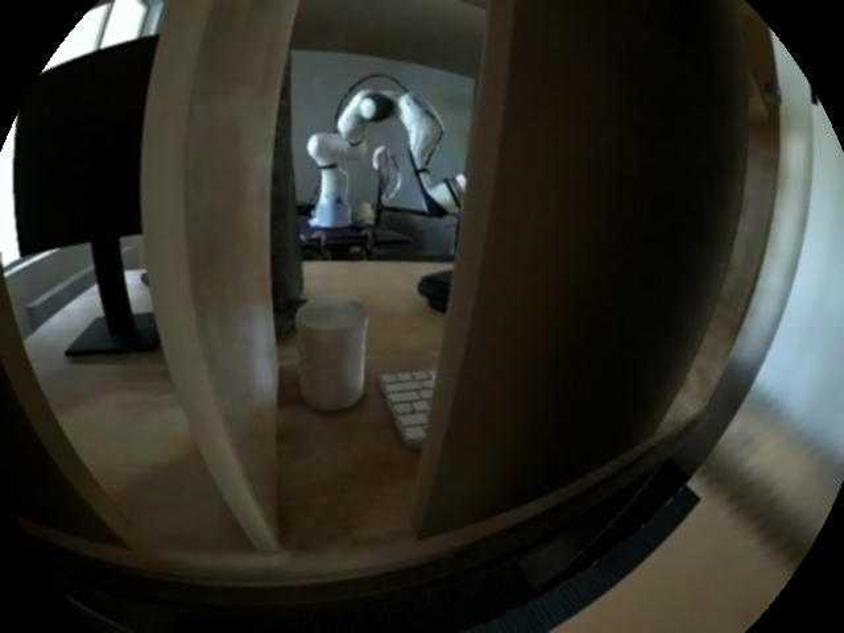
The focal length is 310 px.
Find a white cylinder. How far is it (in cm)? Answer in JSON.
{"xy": [336, 356], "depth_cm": 26.7}
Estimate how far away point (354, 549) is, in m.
0.165
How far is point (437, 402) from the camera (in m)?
0.140
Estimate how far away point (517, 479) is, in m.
0.182
